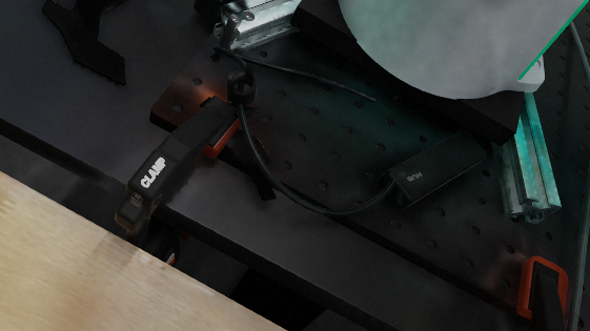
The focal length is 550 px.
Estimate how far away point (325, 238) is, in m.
0.331
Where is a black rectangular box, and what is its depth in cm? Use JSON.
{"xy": [452, 154], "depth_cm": 37.0}
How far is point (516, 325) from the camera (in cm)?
33.7
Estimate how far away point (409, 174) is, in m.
0.348
